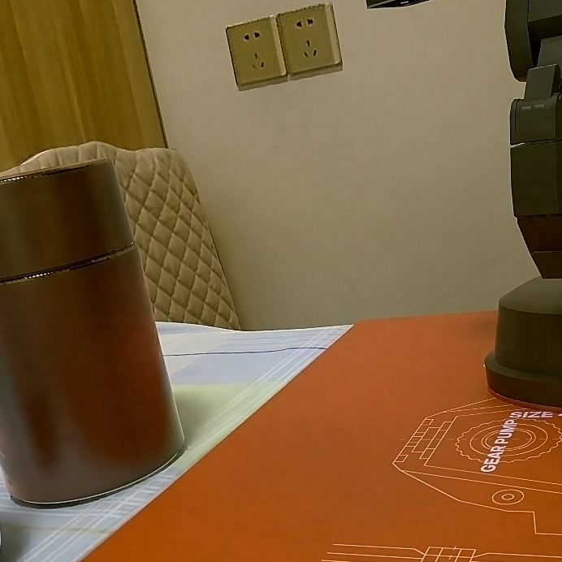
Q: What distance separates the brown canister at (74, 256) from the camera? Tell me briefly.
A: Roughly 466 millimetres.
Q: Which is farther from the spot the photo was taken from, the point at (355, 335) or the point at (507, 304)? Answer in a sentence.
A: The point at (355, 335) lies farther out.
Q: how far away is the point at (125, 538) from the camera in this shot
Answer in a sentence.
A: That's 424 millimetres.
Q: Estimate the camera's range to the point at (104, 475). Tell me briefly.
A: Approximately 482 millimetres.
Q: Judging from the image, how far is the point at (507, 304) from the brown canister at (74, 256)? Tell me briefly.
A: About 248 millimetres.
Q: need distance the point at (552, 436) to the point at (355, 335)
Tell me briefly.
A: Roughly 279 millimetres.
Q: How far is the point at (426, 505) away from the point at (125, 538)? Answer in a sentence.
A: That's roughly 149 millimetres.
